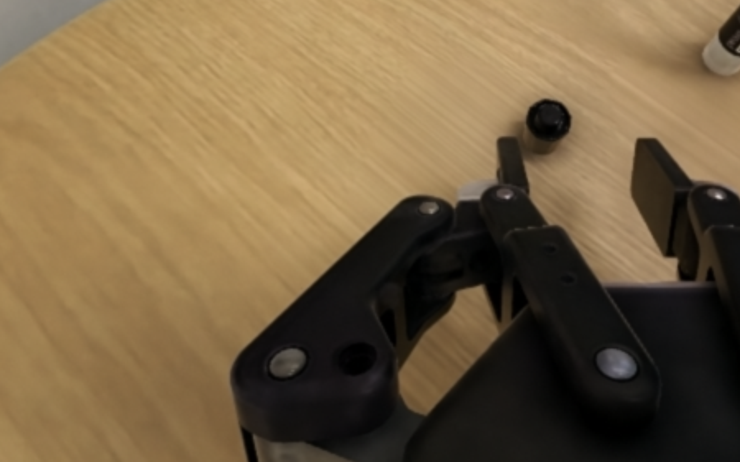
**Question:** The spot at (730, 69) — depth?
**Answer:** 18.7 cm

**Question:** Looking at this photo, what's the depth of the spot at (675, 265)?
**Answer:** 18.8 cm

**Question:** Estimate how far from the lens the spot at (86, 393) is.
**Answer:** 23.0 cm

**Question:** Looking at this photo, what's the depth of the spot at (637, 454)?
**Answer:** 6.6 cm

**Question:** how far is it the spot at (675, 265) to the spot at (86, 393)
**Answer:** 22.6 cm

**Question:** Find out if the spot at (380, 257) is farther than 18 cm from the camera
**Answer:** nope

